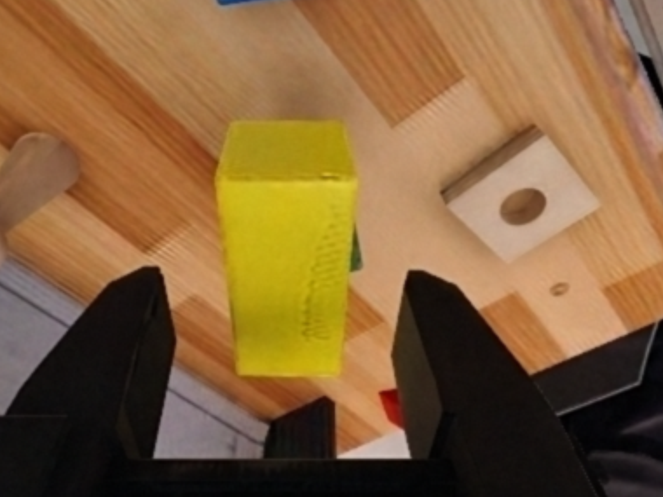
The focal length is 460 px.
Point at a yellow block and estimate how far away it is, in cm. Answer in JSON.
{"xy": [311, 203], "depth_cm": 9.1}
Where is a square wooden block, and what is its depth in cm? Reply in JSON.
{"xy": [548, 199], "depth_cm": 17.6}
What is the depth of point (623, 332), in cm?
23.4
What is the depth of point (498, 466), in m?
0.06
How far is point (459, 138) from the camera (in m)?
0.17
